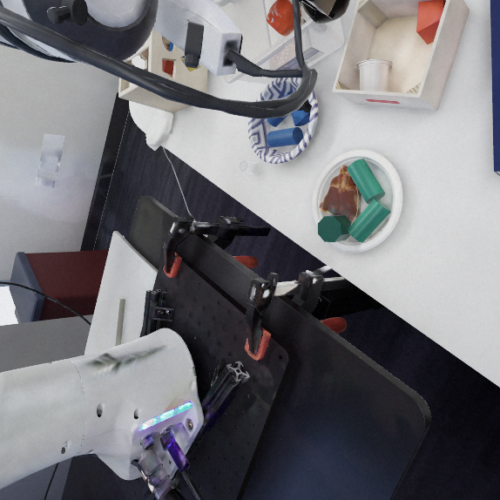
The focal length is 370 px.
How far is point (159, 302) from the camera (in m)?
0.621
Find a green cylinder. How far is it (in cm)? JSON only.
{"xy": [369, 221], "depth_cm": 51.6}
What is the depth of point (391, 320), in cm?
128.9
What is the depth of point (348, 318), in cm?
140.2
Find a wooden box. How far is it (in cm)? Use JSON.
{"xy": [415, 72], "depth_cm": 51.7}
